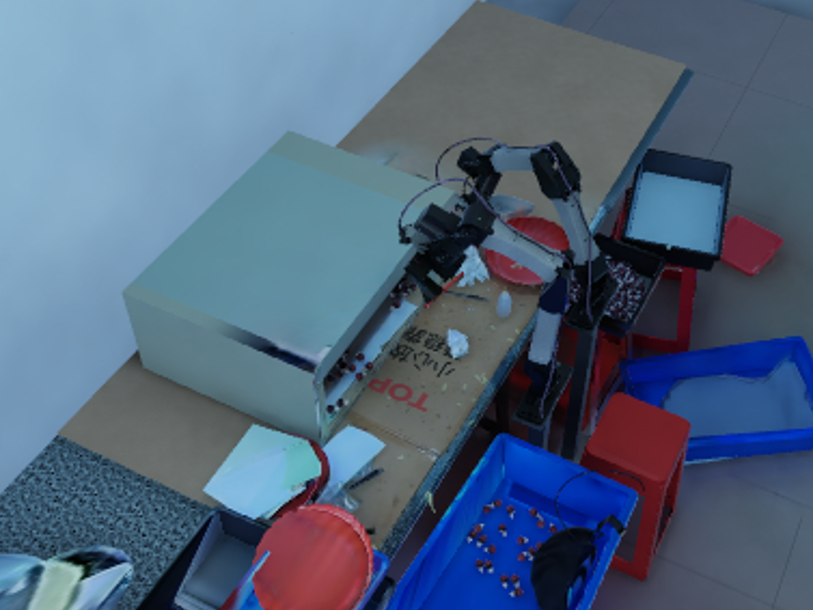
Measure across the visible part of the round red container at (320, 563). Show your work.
Actual span ~ 23.7 cm
Edge pixels: (258, 566), (373, 566)
Apparent span = 373 - 258 = 115 px
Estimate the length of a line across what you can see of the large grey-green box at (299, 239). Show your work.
Actual span ~ 73.0 cm
Edge pixels: (226, 402), (340, 149)
Apparent span = sqrt((340 - 226)**2 + (402 - 149)**2) = 277 px
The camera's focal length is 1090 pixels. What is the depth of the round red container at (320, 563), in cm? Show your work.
Depth = focal length * actual span / apparent span = 1090 * 23.7 / 115 = 224.6 cm
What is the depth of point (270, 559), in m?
2.228
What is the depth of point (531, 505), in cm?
278.2
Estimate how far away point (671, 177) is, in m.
3.743
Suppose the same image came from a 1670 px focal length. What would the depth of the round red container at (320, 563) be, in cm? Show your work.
Depth = focal length * actual span / apparent span = 1670 * 23.7 / 115 = 344.2 cm
